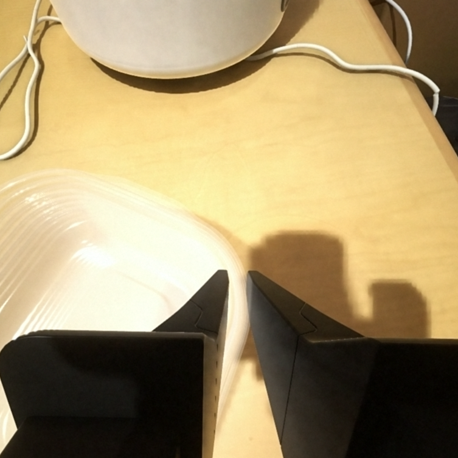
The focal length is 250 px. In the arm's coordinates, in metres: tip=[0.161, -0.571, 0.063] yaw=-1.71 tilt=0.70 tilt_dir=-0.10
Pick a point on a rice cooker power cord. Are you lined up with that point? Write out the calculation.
Rice cooker power cord: pixel (23, 54)
Going straight down, the gripper lands at: (233, 284)
Error right in the image ~ -0.248 m
Error up in the image ~ 0.288 m
Image right, in the arm's axes = (cos(yaw), sin(yaw)) = (cos(-1.71), sin(-1.71)) = (-0.139, -0.990)
Image up, in the arm's axes = (-sin(yaw), cos(yaw)) = (0.990, -0.139)
Move = error right * image right + error up * image up = -0.248 * (-0.139, -0.990) + 0.288 * (0.990, -0.139) = (0.320, 0.205) m
New position = tip + move = (0.161, -0.571) + (0.320, 0.205) = (0.481, -0.366) m
Distance to move = sqrt(0.320**2 + 0.205**2) = 0.380 m
Lined up (within 0.02 m)? 0.380 >= 0.02, so no
